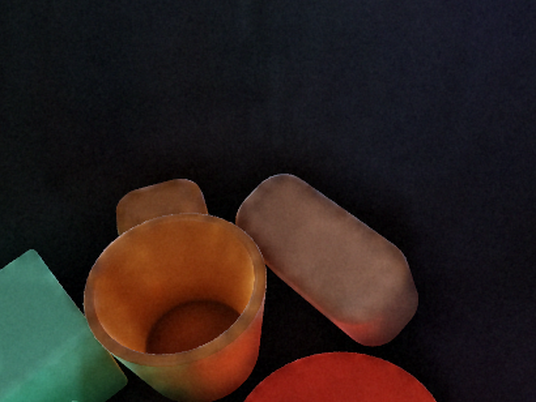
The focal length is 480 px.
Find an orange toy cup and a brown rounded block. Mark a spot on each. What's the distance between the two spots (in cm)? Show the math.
Orange toy cup: at (141, 290), depth ≈ 8.9 cm
Brown rounded block: at (381, 308), depth ≈ 7.2 cm
Offset across the image ≈ 4.2 cm
Depth offset = 8.9 - 7.2 = 1.7 cm
Distance = √(offset across the image² + depth offset²) = √(4.2² + 1.7²) = 4.5 cm
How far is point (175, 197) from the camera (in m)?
0.090
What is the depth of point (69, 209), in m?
0.109
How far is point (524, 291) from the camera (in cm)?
7.7
